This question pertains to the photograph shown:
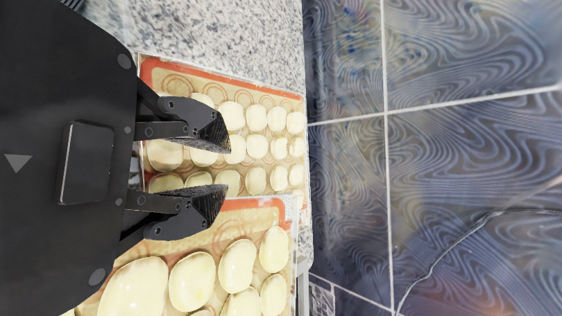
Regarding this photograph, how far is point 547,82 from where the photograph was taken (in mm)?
261

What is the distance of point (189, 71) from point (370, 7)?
1.364 feet

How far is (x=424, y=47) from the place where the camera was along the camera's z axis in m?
0.37

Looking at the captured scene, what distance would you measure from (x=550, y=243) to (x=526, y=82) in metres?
0.24

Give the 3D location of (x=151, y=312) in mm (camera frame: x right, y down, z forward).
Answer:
(-110, 135, 194)

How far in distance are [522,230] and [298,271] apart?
36.9cm

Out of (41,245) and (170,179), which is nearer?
(41,245)

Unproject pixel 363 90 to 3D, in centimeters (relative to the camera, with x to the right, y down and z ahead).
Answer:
(20.2, -16.0, 46.7)

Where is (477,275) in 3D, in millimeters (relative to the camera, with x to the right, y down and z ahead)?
(353, 209, 330)

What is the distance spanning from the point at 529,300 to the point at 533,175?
0.20m

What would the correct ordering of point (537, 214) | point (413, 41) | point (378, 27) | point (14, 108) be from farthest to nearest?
point (378, 27), point (413, 41), point (537, 214), point (14, 108)

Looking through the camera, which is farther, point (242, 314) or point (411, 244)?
point (411, 244)

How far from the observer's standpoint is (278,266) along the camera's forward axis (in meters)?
0.29

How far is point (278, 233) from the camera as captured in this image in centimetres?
30.2

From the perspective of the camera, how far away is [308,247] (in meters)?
0.56

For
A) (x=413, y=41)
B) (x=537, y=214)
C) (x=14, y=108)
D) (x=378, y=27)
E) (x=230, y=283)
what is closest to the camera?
(x=14, y=108)

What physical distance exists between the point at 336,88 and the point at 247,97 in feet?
0.79

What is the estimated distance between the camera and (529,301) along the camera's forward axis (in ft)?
0.94

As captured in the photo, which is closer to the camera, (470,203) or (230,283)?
(230,283)

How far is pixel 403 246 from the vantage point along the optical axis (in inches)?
16.51

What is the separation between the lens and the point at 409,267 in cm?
41.3

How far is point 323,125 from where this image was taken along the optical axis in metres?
0.56

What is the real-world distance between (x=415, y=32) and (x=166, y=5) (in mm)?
446
